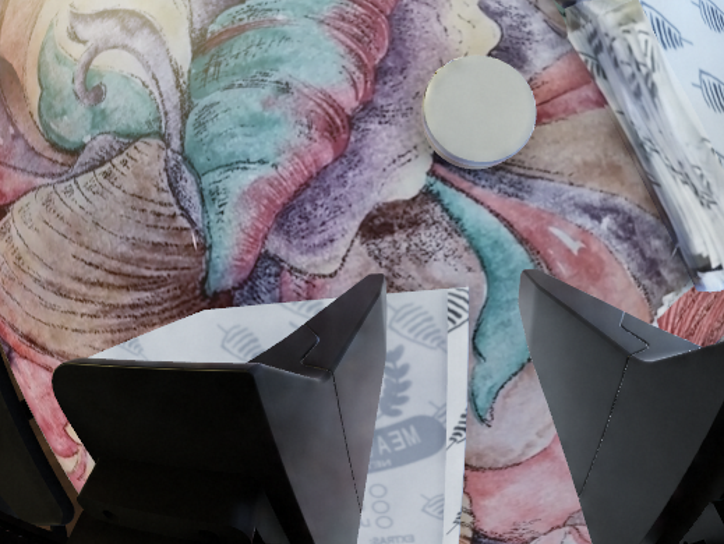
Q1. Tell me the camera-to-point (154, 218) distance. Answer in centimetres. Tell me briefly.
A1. Point (154, 218) sits about 17.7 cm away.

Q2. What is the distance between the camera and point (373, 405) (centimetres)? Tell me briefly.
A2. The depth is 8.8 cm.

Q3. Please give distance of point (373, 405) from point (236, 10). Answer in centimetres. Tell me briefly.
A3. 16.9 cm

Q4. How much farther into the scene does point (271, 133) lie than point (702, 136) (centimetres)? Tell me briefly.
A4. By about 5.4 cm.

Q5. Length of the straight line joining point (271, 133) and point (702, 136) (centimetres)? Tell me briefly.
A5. The distance is about 16.1 cm.

